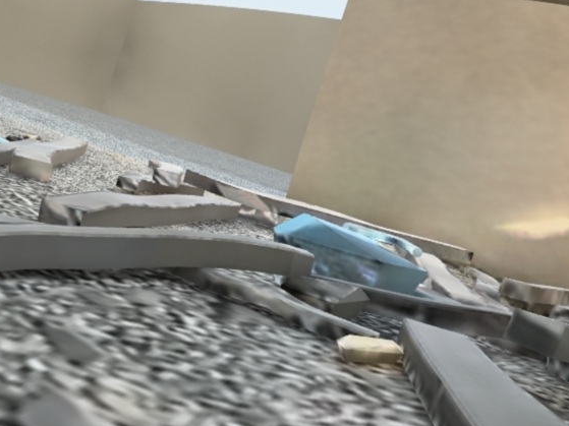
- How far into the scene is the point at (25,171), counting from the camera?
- 50.3 cm
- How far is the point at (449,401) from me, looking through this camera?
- 19.4 cm
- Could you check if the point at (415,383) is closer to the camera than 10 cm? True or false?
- false
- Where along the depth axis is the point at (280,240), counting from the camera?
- 40.5 cm
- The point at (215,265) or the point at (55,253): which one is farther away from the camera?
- the point at (215,265)
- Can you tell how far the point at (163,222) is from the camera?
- 50.1 cm
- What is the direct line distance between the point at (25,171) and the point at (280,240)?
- 31.5 cm
